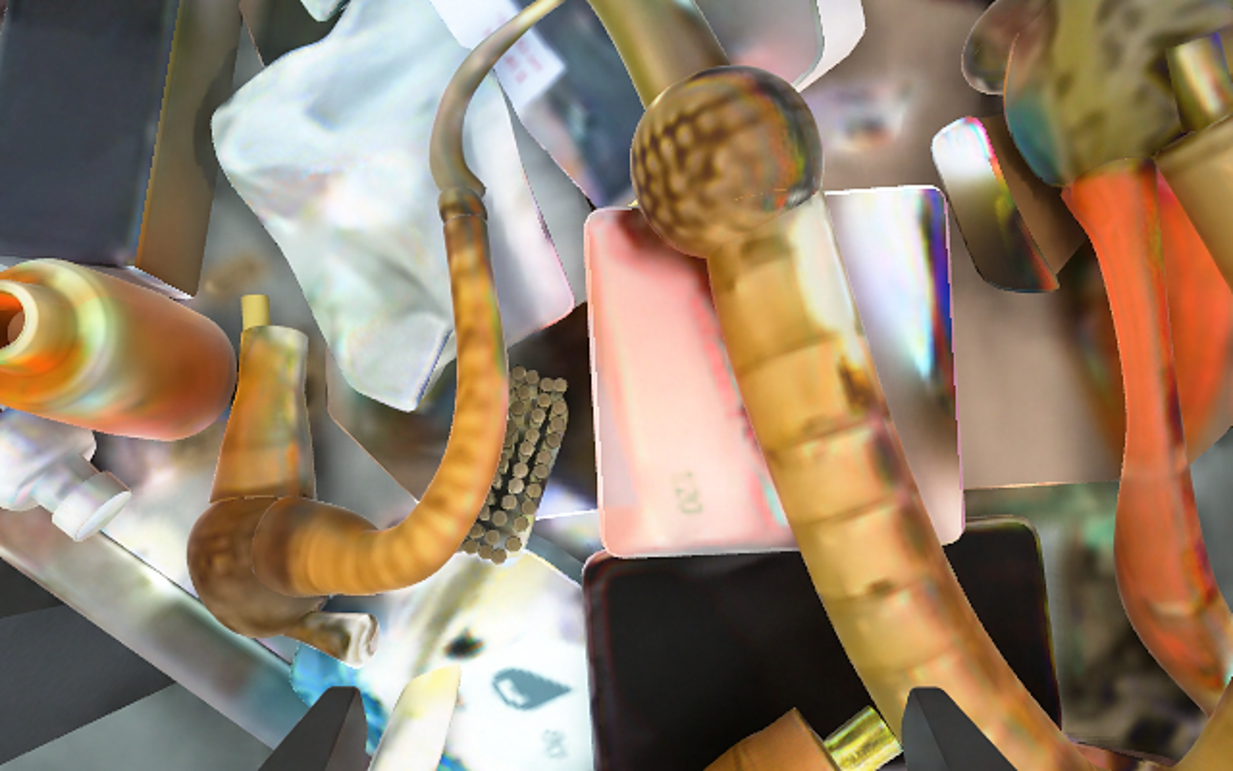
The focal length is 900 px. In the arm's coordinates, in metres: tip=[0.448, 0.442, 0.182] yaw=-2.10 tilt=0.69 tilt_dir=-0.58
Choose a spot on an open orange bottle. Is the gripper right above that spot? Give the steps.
Open orange bottle: at (164, 367)
Going straight down, the gripper lands at: (599, 589)
Gap right in the image ≈ -0.129 m
Gap up in the image ≈ 0.067 m
Image right, in the arm's axes = (cos(yaw), sin(yaw)) = (cos(-2.10), sin(-2.10)) = (-0.505, -0.863)
Image up, in the arm's axes = (-sin(yaw), cos(yaw)) = (0.863, -0.505)
Move = gap right × image right + gap up × image up = -0.129 × (-0.505, -0.863) + 0.067 × (0.863, -0.505) = (0.123, 0.077) m
New position = tip + move = (0.448, 0.442) + (0.123, 0.077) = (0.571, 0.519) m
Length of the move = √(0.123² + 0.077²) = 0.145 m
Lined up (within 0.02 m)? 0.145 ≥ 0.02, so no
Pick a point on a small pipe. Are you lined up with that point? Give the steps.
Small pipe: at (276, 575)
Going straight down, the gripper lands at: (599, 589)
Gap right in the image ≈ -0.098 m
Gap up in the image ≈ 0.007 m
Image right, in the arm's axes = (cos(yaw), sin(yaw)) = (cos(-2.10), sin(-2.10)) = (-0.505, -0.863)
Image up, in the arm's axes = (-sin(yaw), cos(yaw)) = (0.863, -0.505)
Move = gap right × image right + gap up × image up = -0.098 × (-0.505, -0.863) + 0.007 × (0.863, -0.505) = (0.056, 0.081) m
New position = tip + move = (0.448, 0.442) + (0.056, 0.081) = (0.504, 0.523) m
Length of the move = √(0.056² + 0.081²) = 0.098 m
Lined up (within 0.02 m)? 0.098 ≥ 0.02, so no
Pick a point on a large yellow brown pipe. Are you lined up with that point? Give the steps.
Large yellow brown pipe: at (760, 182)
Going straight down, the gripper lands at: (599, 589)
Gap right in the image ≈ 0.040 m
Gap up in the image ≈ 0.112 m
Image right, in the arm's axes = (cos(yaw), sin(yaw)) = (cos(-2.10), sin(-2.10)) = (-0.505, -0.863)
Image up, in the arm's axes = (-sin(yaw), cos(yaw)) = (0.863, -0.505)
Move = gap right × image right + gap up × image up = 0.040 × (-0.505, -0.863) + 0.112 × (0.863, -0.505) = (0.076, -0.091) m
New position = tip + move = (0.448, 0.442) + (0.076, -0.091) = (0.524, 0.351) m
Length of the move = √(0.076² + (-0.091)²) = 0.119 m
Lined up (within 0.02 m)? 0.119 ≥ 0.02, so no
